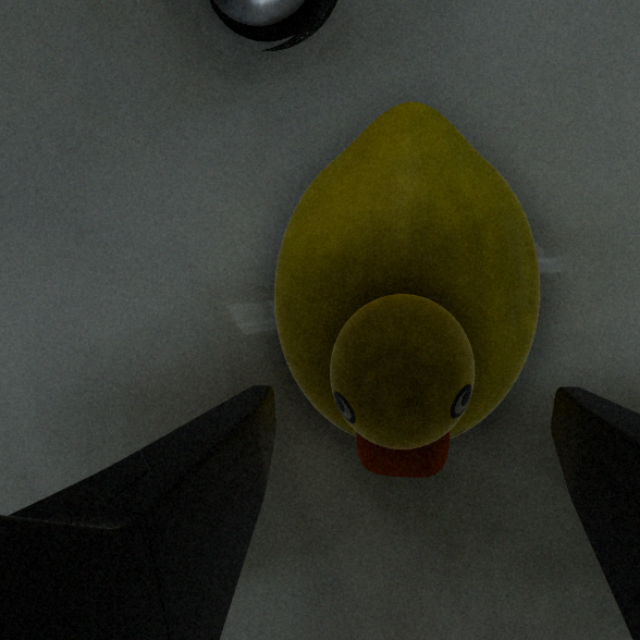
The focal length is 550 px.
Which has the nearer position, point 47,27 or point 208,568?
point 208,568

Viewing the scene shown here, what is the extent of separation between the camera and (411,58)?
0.172 m

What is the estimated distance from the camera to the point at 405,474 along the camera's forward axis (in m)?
0.123

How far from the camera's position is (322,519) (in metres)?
0.174

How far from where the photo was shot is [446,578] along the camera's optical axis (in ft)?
0.554

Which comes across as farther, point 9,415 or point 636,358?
point 9,415

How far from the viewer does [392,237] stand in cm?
13.6

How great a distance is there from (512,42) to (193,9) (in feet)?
0.334

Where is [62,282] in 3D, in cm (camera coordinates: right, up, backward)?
(-8.2, 1.2, -18.0)

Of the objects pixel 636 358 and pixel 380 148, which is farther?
pixel 636 358

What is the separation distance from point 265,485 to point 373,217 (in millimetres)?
71

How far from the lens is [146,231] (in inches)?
7.01

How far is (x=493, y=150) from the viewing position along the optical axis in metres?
0.168

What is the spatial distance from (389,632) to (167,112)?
17.9 centimetres

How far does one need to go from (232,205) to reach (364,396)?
0.301 feet

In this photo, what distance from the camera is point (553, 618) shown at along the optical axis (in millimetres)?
162

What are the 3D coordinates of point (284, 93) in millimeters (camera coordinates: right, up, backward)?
(-11, 72, -179)

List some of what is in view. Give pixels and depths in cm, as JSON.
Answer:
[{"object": "yellow duck", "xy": [388, 345], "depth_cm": 10.8}]
